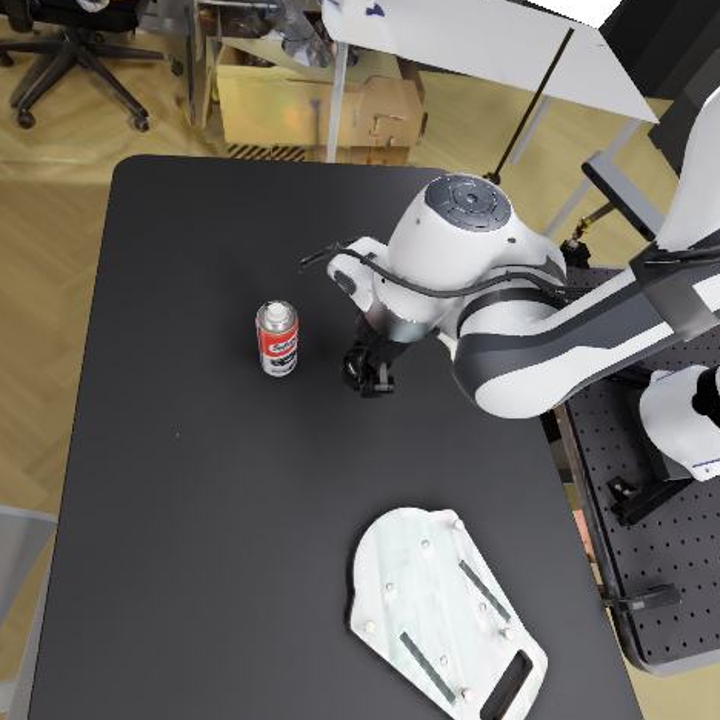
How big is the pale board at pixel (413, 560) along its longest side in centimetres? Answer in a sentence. I'd put the pale board at pixel (413, 560) at 28.4 cm.
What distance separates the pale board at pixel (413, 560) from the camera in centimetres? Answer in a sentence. It's 57.3 cm away.
